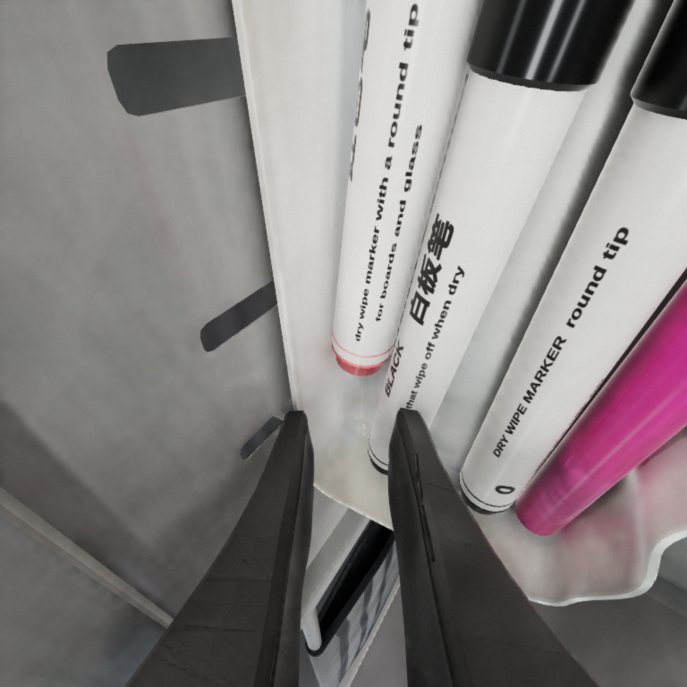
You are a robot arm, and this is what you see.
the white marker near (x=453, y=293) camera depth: 6.9 cm
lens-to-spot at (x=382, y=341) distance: 8.9 cm
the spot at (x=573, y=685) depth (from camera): 4.7 cm
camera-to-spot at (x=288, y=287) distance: 7.4 cm
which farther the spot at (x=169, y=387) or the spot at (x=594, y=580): the spot at (x=594, y=580)
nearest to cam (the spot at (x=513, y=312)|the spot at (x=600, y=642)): the spot at (x=513, y=312)
